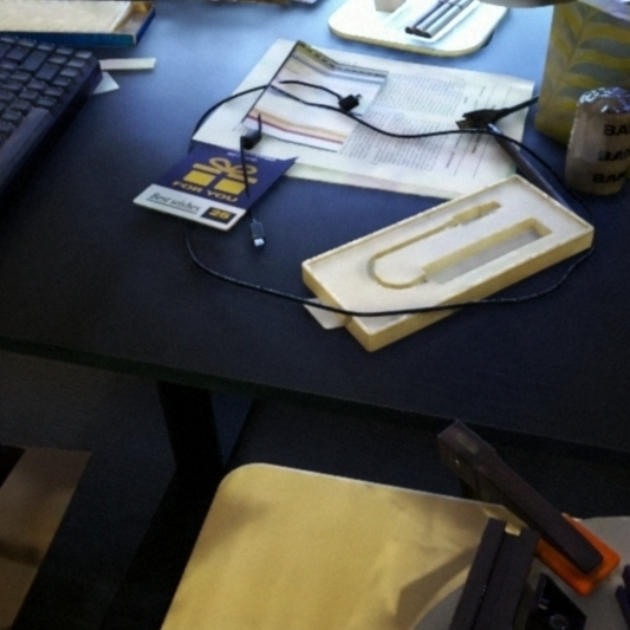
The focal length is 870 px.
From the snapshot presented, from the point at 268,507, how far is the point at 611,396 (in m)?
0.237

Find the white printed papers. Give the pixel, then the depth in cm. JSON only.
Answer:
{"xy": [452, 166], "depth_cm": 75.2}

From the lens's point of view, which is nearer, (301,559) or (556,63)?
(301,559)

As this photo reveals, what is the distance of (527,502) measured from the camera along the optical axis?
42.8 cm

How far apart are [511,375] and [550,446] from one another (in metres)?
0.056

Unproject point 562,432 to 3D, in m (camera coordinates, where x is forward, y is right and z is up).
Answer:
(0.535, 0.153, -0.073)

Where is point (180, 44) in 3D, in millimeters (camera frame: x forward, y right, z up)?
(956, -149, 299)

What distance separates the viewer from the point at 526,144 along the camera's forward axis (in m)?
0.779

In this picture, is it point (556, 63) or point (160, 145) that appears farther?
point (160, 145)

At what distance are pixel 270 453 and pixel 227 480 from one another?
3.187ft

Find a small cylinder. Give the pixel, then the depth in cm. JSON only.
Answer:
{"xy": [598, 138], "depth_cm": 67.7}

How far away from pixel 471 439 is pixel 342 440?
1.021 metres

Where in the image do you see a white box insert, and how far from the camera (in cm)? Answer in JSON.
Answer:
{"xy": [419, 265], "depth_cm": 63.5}

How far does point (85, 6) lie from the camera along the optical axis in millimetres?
999

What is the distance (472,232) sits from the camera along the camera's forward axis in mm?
661

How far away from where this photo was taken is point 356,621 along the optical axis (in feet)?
1.383

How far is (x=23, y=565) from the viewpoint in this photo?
43.36 inches

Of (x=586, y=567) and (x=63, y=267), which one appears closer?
(x=586, y=567)

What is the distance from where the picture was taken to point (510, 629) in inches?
14.91

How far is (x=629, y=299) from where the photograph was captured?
62.2 cm
